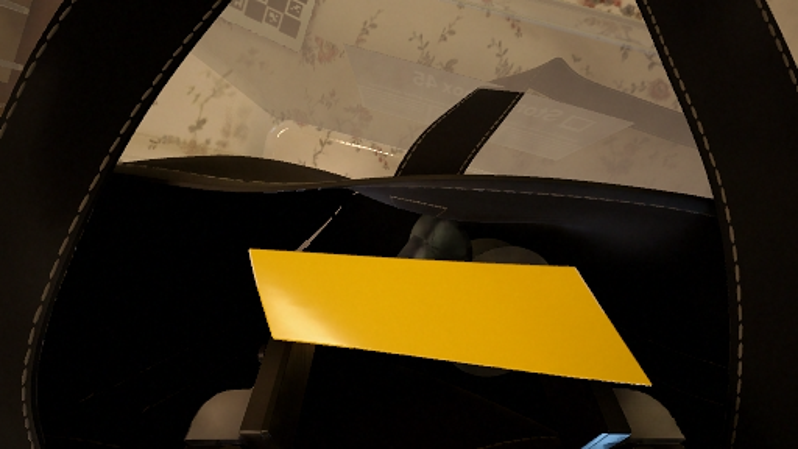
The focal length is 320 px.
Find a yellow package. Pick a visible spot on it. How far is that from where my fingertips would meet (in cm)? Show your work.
Where the fingertips would meet: pixel (422, 290), depth ≈ 10.7 cm
Yellow package: pixel (511, 307), depth ≈ 7.3 cm
Ahead = object depth - fingertip depth = 7.3 - 10.7 = -3.4 cm
Right of the fingertips ≈ 1.8 cm
Down from the fingertips ≈ -0.3 cm
Straight-line distance = √(ahead² + right² + down²) = √((-3.4)² + 1.8² + (-0.3)²) = 3.9 cm
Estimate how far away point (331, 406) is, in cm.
17.8
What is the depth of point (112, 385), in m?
0.147
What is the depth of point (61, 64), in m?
0.078
